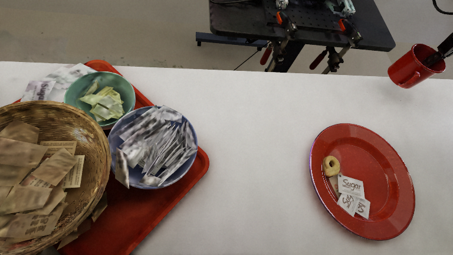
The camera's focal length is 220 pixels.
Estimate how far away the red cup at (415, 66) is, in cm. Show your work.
Physical size ≈ 8.1 cm
Edge pixels: (404, 54), (426, 79)
Size in the image = √((426 − 404)² + (79 − 54)²) = 33 px
Distance = focal length × physical size / size in the image = 220 × 8.1 / 33 = 54.0 cm
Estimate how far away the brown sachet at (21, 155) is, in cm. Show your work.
Physical size ≈ 3.9 cm
Edge pixels: (19, 166), (24, 141)
Size in the image = √((24 − 19)² + (166 − 141)²) = 25 px
Distance = focal length × physical size / size in the image = 220 × 3.9 / 25 = 34.3 cm
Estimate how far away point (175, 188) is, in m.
0.417
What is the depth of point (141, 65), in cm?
158.1
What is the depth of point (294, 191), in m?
0.465
